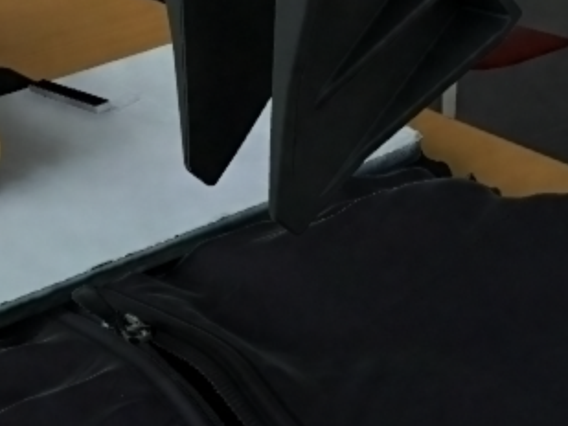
The depth of pixel <269, 235> is 374 millimetres.
The depth of pixel <83, 406> is 280 millimetres.
The depth of pixel <105, 347> is 311 millimetres.
